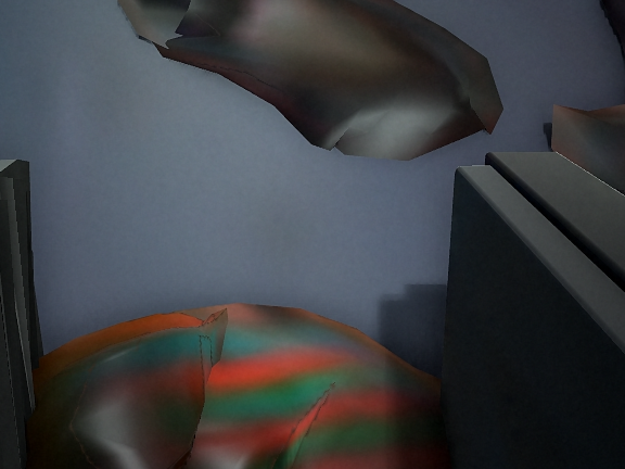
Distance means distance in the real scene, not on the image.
The distance of the spot at pixel 264,320 from the spot at pixel 203,434 is about 18 millimetres.
The distance of the spot at pixel 342,143 from the spot at pixel 115,442 is about 52 millimetres.
The distance of the spot at pixel 416,225 from the spot at pixel 138,309 is about 34 millimetres.
The spot at pixel 342,143 is at a depth of 113 millimetres.
Between the spot at pixel 416,225 and the spot at pixel 203,434, the greater distance from the camera belongs to the spot at pixel 416,225.
In this image, the depth of the spot at pixel 138,309 is roughly 98 millimetres.
Looking through the camera, the spot at pixel 477,378 is about 72 millimetres away.
The spot at pixel 115,442 appears at a camera distance of 75 millimetres.
